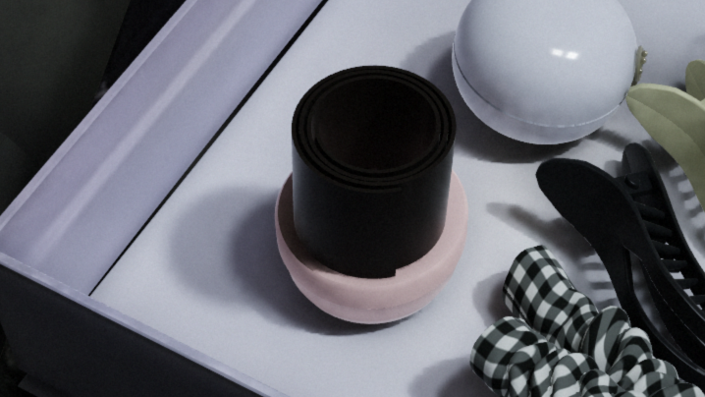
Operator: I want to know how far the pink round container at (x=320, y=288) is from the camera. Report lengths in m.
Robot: approximately 0.39 m
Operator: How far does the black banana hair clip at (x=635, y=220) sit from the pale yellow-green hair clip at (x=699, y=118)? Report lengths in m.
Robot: approximately 0.04 m
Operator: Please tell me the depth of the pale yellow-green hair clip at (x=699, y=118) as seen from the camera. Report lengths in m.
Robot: approximately 0.42 m
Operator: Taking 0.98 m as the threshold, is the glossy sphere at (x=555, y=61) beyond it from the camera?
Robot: nope
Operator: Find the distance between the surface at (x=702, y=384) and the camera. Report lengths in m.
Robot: approximately 0.38 m
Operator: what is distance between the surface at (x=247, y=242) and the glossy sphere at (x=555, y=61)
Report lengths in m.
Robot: approximately 0.10 m
